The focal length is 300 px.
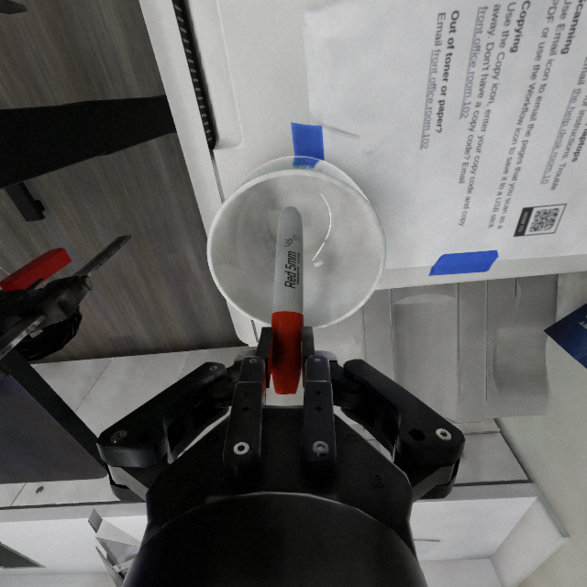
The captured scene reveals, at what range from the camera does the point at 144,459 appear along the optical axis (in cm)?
10.2

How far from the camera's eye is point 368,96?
220 mm

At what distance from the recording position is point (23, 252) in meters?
1.39

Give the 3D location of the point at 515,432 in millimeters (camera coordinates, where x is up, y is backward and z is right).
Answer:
(-482, -1024, 771)

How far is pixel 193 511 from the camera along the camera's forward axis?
0.210 ft

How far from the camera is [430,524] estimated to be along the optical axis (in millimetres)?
1033

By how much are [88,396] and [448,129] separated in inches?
69.82

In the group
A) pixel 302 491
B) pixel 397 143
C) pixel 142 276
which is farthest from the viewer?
pixel 142 276

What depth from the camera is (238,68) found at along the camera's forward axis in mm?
212

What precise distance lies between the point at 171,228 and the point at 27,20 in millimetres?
756

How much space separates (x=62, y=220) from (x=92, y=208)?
15.9cm

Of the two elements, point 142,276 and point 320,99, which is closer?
point 320,99

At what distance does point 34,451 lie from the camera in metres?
0.29

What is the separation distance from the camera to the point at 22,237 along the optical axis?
134.6 centimetres

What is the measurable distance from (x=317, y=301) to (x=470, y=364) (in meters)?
0.30

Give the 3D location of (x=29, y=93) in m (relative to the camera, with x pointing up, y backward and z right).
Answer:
(0.708, -1.045, -0.932)

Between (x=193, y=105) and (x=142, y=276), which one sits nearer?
(x=193, y=105)
